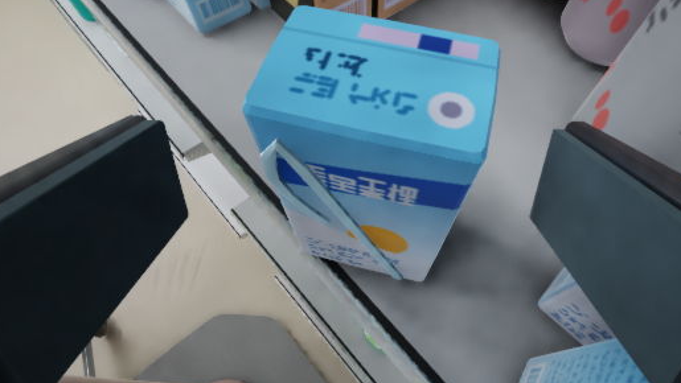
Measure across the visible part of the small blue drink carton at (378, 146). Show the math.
True span ≈ 4.9 cm
Edge pixels: (247, 122), (481, 166)
Apparent span = √((481 − 247)² + (166 − 122)²) = 238 px
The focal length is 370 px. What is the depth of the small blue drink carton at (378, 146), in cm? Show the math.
Distance from the camera = focal length × true span ÷ apparent span = 370 × 4.9 ÷ 238 = 7.6 cm
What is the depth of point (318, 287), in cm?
55.9
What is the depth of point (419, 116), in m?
0.074
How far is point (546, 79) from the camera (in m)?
0.200
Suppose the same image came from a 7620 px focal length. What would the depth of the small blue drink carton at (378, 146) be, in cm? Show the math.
Distance from the camera = focal length × true span ÷ apparent span = 7620 × 4.9 ÷ 238 = 156.9 cm
